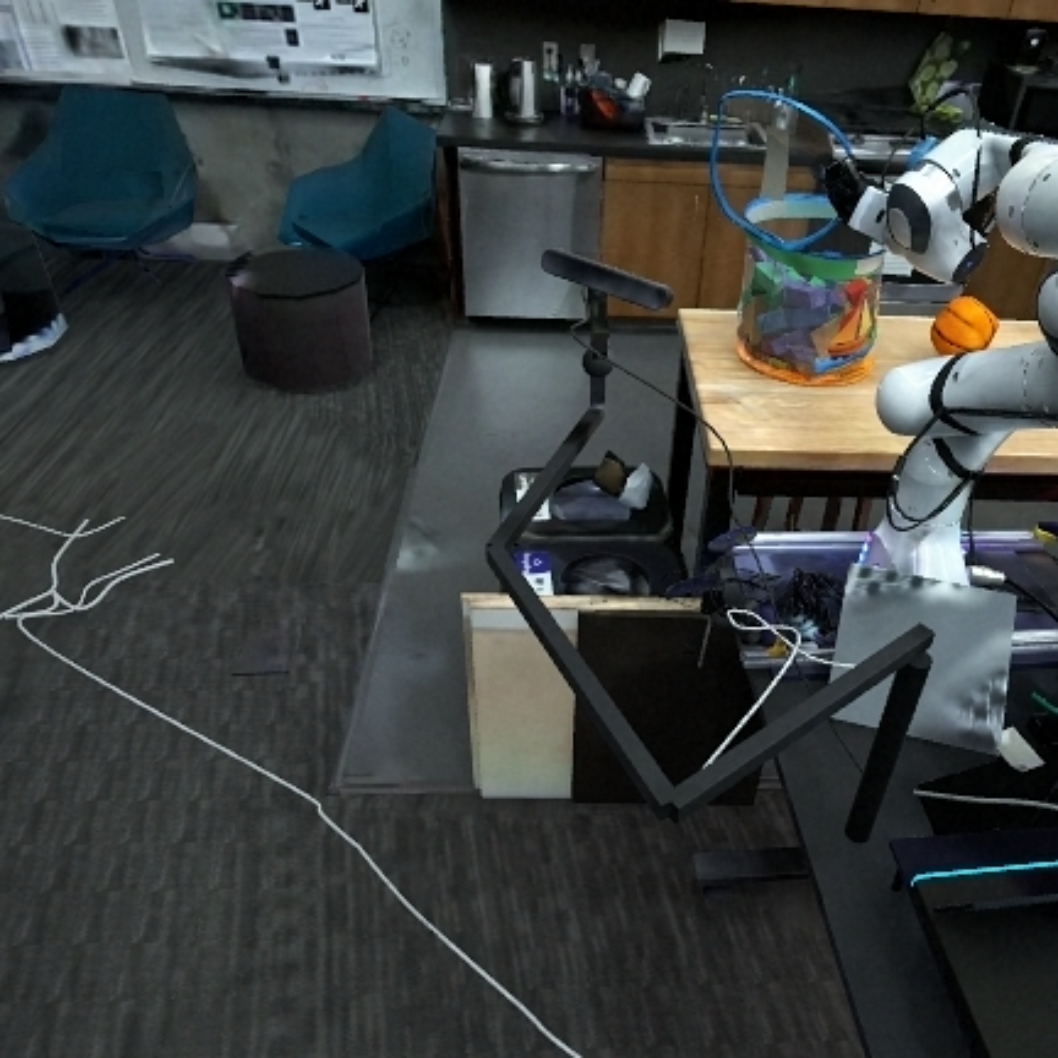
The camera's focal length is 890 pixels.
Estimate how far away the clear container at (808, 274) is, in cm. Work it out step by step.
Real size ~ 55.5 cm
Opposite edges: (781, 95), (825, 386)
Size in pixels = sqrt((825 - 781)**2 + (386 - 95)**2) = 294 px
Distance from the camera = focal length * real size / size in pixels = 890 * 55.5 / 294 = 168.0 cm
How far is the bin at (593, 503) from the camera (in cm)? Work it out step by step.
Real size ~ 22.3 cm
Opposite edges: (573, 521), (646, 463)
Size in pixels = sqrt((646 - 573)**2 + (521 - 463)**2) = 93 px
Distance from the camera = focal length * real size / size in pixels = 890 * 22.3 / 93 = 213.4 cm
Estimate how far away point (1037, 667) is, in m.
1.337
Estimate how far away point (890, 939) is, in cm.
98.0
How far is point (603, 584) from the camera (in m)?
2.009
